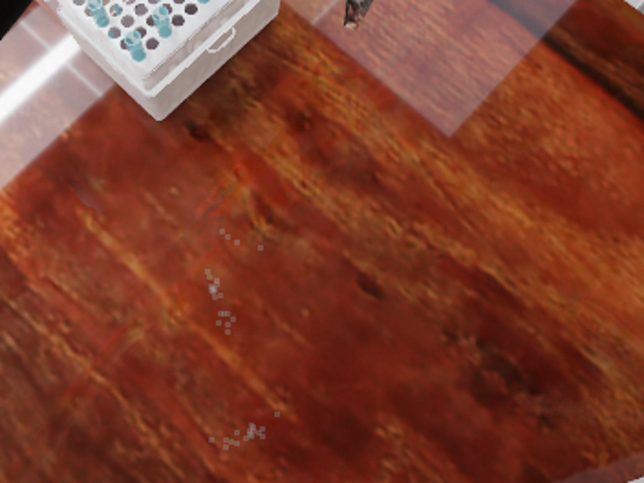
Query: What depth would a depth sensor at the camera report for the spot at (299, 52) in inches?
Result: 17.2 inches
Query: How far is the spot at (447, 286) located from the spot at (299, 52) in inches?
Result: 7.2 inches
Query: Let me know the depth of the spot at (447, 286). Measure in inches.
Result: 16.2 inches
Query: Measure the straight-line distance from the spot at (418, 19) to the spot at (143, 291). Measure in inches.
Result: 10.3 inches
